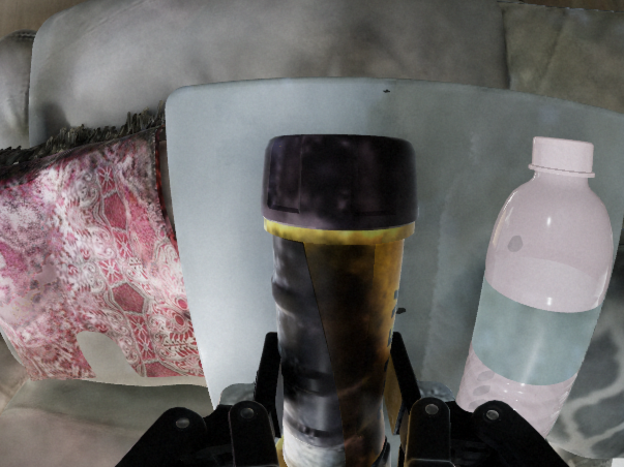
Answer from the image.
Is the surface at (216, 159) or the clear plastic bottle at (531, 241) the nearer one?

clear plastic bottle at (531, 241)

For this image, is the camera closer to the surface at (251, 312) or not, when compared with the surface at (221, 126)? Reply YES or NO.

NO

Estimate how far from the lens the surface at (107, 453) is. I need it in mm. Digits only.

351

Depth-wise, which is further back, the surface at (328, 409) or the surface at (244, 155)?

surface at (244, 155)

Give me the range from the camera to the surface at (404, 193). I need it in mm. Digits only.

91

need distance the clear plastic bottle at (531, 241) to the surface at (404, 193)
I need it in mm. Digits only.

62

